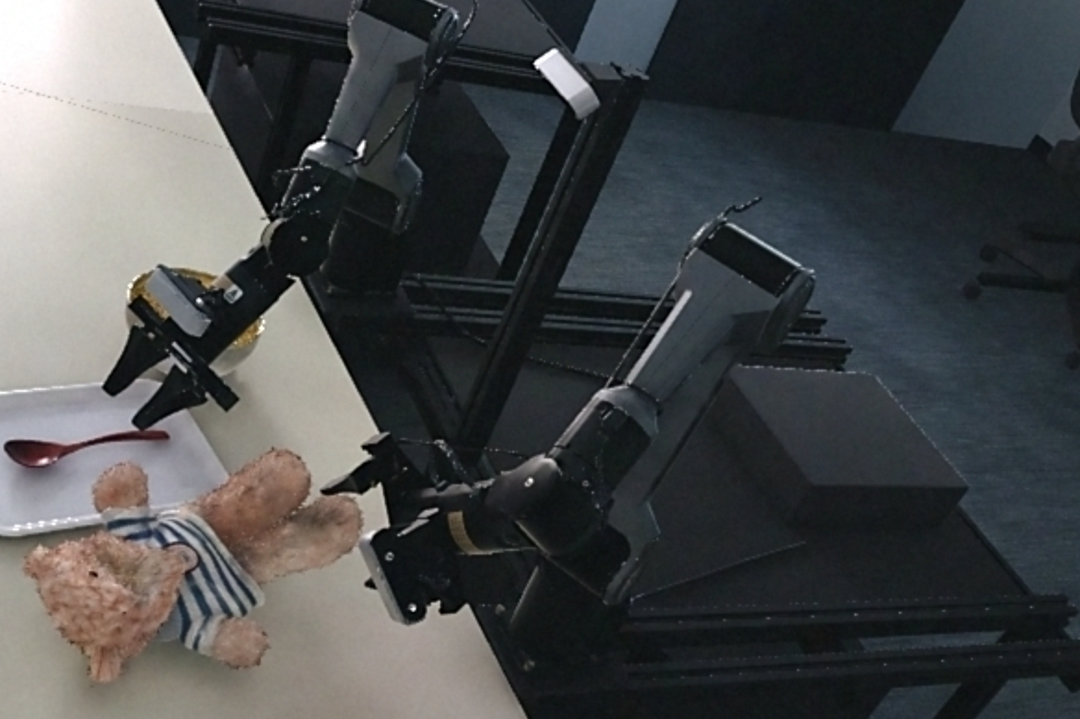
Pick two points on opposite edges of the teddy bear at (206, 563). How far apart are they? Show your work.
Physical size ~ 27.6 cm
Edges: (33, 579), (351, 550)
Apparent size = sqrt((351 - 33)**2 + (579 - 550)**2) = 319 px
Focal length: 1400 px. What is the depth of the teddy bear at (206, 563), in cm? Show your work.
Distance from the camera = focal length * physical size / apparent size = 1400 * 27.6 / 319 = 121.1 cm
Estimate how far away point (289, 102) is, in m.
2.451
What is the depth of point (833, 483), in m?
1.660
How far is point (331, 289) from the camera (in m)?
1.678
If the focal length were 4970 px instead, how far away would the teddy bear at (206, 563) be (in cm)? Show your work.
Distance from the camera = focal length * physical size / apparent size = 4970 * 27.6 / 319 = 430.0 cm
